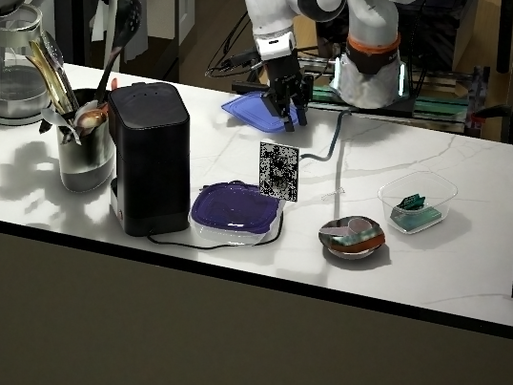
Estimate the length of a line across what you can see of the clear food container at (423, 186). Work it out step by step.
Actual span ~ 15.5 cm
Opposite edges: (384, 217), (451, 183)
Apparent span = sqrt((451 - 384)**2 + (217 - 183)**2) = 75 px
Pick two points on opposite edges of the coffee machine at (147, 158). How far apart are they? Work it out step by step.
Actual span ~ 14.8 cm
Opposite edges: (116, 160), (189, 157)
Apparent span = sqrt((189 - 116)**2 + (160 - 157)**2) = 73 px
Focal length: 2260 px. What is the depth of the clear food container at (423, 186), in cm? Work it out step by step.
Distance from the camera = focal length * actual span / apparent span = 2260 * 15.5 / 75 = 467.1 cm
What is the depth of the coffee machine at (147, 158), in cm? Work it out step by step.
Distance from the camera = focal length * actual span / apparent span = 2260 * 14.8 / 73 = 458.2 cm
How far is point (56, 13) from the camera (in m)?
5.69
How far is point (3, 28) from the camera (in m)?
4.78
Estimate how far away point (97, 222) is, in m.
4.57
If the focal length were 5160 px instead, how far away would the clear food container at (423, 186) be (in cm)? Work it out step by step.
Distance from the camera = focal length * actual span / apparent span = 5160 * 15.5 / 75 = 1066.4 cm
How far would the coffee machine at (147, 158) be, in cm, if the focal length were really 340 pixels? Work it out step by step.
Distance from the camera = focal length * actual span / apparent span = 340 * 14.8 / 73 = 68.9 cm
